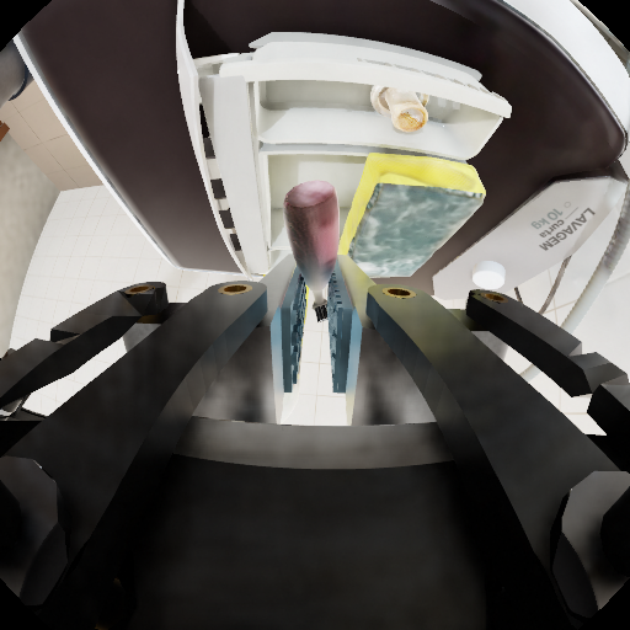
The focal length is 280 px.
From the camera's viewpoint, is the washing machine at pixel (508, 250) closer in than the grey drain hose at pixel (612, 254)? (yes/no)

no

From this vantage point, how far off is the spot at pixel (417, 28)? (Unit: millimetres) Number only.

86

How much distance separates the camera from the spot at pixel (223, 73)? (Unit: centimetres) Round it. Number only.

7

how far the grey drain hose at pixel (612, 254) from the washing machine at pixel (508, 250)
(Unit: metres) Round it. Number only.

0.13

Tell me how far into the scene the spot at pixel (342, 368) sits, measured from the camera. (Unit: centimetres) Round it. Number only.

6

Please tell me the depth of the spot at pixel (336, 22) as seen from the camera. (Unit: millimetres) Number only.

90

